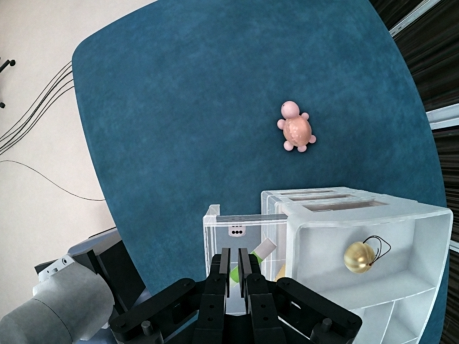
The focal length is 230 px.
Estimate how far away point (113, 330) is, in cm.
7.9
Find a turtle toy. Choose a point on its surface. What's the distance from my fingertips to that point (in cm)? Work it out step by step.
Where the fingertips would meet: pixel (234, 262), depth ≈ 16.7 cm
Turtle toy: pixel (302, 131), depth ≈ 34.3 cm
Forward = object depth − fingertip depth = 34.3 − 16.7 = 17.6 cm
Right of the fingertips ≈ 11.2 cm
Down from the fingertips ≈ -13.4 cm
Total distance = √(forward² + right² + down²) = √(17.6² + 11.2² + (-13.4)²) = 24.8 cm
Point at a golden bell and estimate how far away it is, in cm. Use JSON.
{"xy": [361, 258], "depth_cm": 16.0}
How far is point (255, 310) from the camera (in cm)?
9.5
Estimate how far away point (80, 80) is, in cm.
37.6
